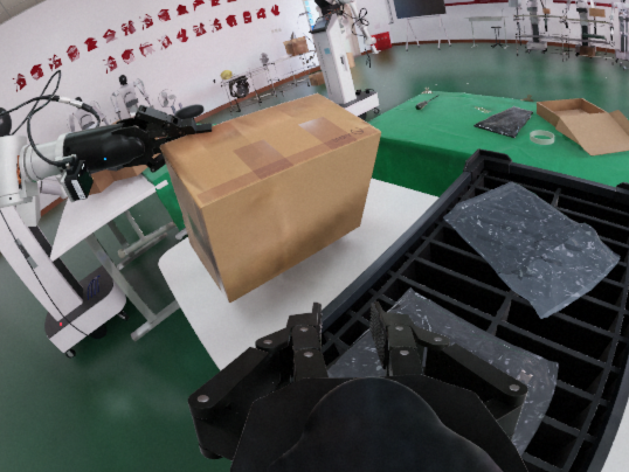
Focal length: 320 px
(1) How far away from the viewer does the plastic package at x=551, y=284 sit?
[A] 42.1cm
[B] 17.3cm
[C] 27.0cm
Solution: C
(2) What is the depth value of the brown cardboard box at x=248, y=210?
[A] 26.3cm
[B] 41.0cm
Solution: B
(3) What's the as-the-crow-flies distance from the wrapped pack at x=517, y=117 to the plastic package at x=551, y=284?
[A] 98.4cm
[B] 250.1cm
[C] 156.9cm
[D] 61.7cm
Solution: A
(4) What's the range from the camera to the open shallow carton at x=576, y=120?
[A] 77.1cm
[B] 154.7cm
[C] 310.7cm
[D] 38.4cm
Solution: A
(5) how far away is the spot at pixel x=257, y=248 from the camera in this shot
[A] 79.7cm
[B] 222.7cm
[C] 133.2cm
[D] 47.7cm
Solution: D
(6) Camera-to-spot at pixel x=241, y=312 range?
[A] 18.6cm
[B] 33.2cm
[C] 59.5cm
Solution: C
